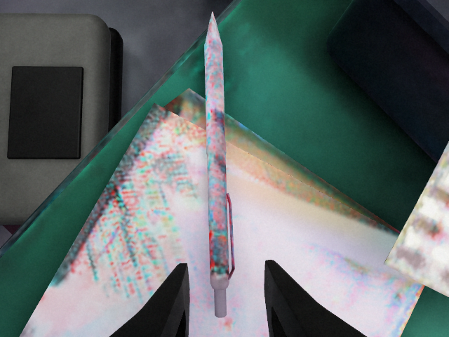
To center on the spot at pixel (146, 210), the arm must translate left.
For the TCP to aim directly at the spot at pixel (243, 295), the required in-plane correction is 0.3 inches right and 1.3 inches down.
Relative to the gripper, the spot at pixel (317, 10) is on the right.
